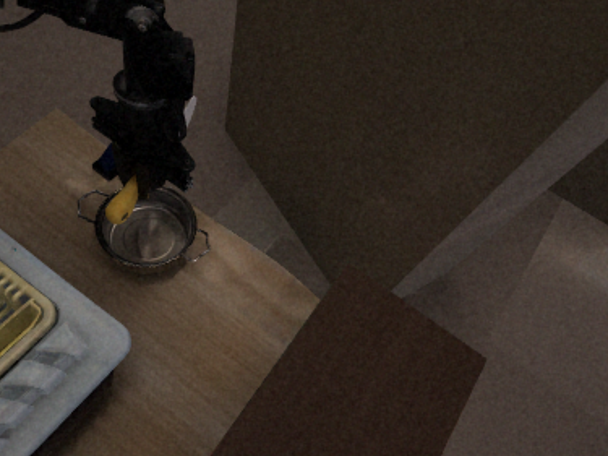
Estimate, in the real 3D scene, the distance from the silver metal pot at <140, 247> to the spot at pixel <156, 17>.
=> Approximately 27.1cm.
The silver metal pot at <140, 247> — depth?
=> I'd estimate 52.4cm.
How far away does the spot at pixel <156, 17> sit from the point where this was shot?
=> About 31.5cm from the camera.
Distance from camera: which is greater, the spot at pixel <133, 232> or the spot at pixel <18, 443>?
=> I think the spot at pixel <133, 232>.
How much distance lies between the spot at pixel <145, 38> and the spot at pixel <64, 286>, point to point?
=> They're about 21.0cm apart.
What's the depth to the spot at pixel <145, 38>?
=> Depth: 32.0cm.
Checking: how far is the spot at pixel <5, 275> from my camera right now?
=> 39.1cm, roughly.
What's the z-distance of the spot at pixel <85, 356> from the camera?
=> 37.5cm from the camera.
